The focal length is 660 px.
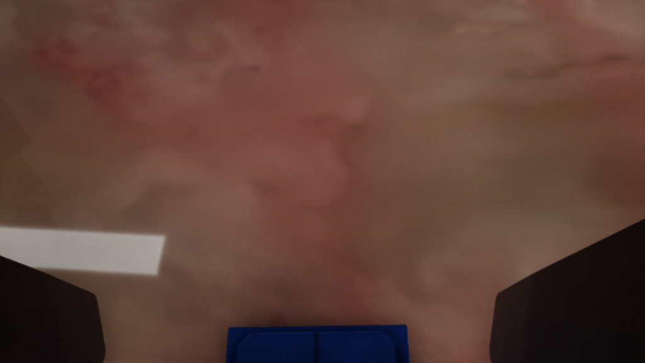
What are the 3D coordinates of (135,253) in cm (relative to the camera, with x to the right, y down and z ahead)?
(-4.1, 1.6, 14.5)

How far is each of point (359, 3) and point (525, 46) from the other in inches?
1.83

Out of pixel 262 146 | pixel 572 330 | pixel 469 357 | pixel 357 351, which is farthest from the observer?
pixel 262 146

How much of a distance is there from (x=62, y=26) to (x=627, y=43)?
15.3cm

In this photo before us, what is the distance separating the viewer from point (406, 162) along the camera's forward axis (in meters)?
0.156

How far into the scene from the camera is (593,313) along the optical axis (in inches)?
2.59

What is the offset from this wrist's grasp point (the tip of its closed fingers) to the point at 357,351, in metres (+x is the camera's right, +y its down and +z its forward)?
(0.010, 0.007, 0.008)

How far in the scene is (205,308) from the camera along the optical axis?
0.138 metres

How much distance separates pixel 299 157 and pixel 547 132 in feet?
0.198

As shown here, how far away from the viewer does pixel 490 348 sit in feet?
0.336

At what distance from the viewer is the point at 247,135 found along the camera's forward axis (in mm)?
161

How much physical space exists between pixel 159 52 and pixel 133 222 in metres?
0.051

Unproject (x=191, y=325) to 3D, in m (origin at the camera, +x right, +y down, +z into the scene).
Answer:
(-0.027, 0.030, 0.137)

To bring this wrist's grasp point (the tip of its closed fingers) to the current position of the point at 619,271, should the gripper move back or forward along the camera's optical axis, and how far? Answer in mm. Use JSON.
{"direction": "back", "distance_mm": 41}

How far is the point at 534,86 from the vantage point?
16.6 cm

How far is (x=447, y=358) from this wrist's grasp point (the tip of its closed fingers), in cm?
4.4

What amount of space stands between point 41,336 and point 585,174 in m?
0.122

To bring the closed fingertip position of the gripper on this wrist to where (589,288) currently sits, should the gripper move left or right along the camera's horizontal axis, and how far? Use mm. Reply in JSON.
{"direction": "right", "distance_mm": 31}

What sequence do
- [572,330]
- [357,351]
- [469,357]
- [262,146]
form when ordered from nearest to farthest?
[572,330], [357,351], [469,357], [262,146]

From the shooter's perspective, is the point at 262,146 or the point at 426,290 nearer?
the point at 426,290

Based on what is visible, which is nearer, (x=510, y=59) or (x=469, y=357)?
(x=469, y=357)

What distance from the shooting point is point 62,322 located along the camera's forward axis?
86 mm

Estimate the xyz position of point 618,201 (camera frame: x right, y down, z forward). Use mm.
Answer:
(67, 5, 149)

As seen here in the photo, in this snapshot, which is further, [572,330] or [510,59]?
[510,59]

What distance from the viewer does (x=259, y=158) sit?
0.517 ft

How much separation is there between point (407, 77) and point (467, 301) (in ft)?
0.201

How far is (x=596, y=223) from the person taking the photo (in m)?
0.146
